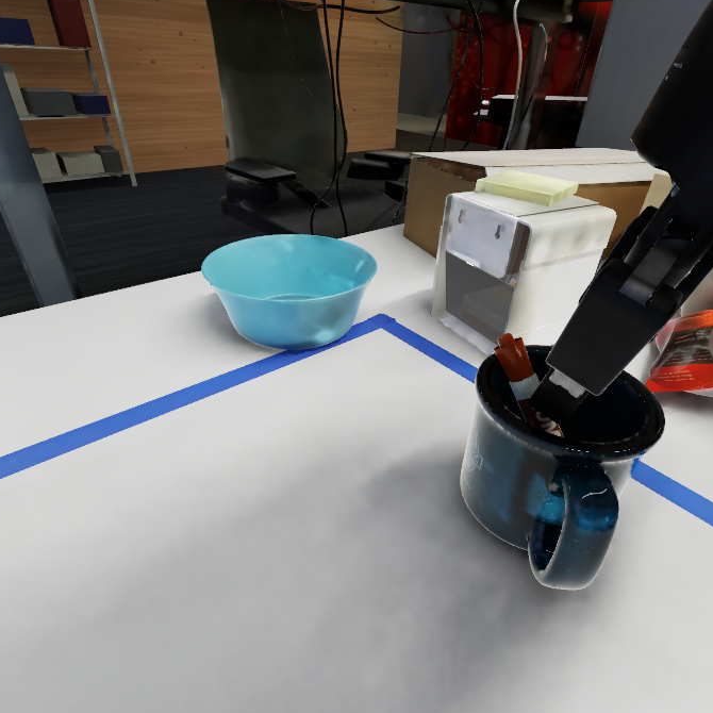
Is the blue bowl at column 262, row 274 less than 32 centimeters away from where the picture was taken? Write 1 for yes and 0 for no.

0

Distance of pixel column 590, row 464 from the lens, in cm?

Around 22.1 centimeters.

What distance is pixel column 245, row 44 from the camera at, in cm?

Around 140.9 centimeters.

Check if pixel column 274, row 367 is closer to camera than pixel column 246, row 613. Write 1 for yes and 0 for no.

0

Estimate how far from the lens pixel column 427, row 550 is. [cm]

Around 27.1 centimeters.

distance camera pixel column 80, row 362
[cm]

Around 43.2 centimeters.

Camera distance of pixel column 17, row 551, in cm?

Around 26.7 centimeters.

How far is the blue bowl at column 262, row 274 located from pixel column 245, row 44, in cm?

Around 122.2 centimeters.

